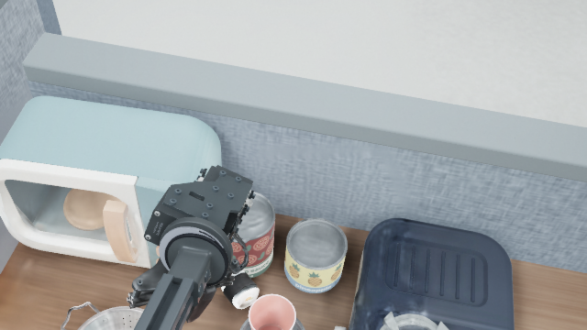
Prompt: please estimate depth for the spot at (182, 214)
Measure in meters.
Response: 0.421 m

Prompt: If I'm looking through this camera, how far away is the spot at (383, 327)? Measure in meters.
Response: 0.617 m

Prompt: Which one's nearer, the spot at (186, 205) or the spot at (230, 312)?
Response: The spot at (186, 205)

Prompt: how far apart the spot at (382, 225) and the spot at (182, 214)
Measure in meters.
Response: 0.326 m

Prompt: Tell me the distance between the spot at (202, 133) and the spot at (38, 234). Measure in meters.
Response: 0.216 m

